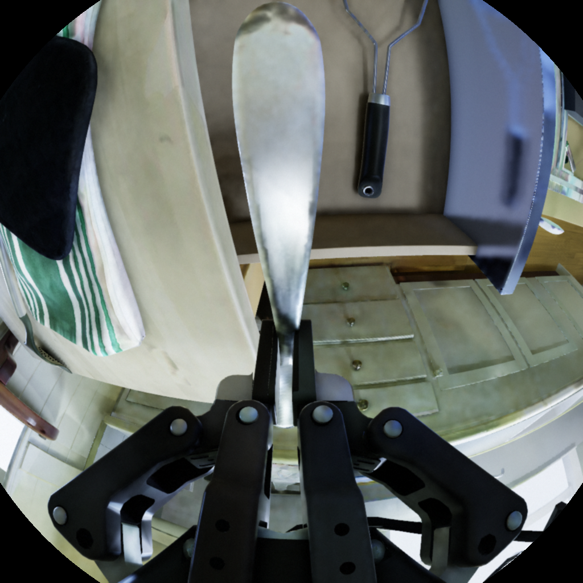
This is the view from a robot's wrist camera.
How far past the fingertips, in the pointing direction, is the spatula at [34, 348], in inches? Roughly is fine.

2in ahead.

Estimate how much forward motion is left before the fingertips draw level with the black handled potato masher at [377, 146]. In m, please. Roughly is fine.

0.19m along the approach axis.

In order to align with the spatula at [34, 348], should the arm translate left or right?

I'd say left.

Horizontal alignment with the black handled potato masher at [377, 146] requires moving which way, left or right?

Confirmed: right.

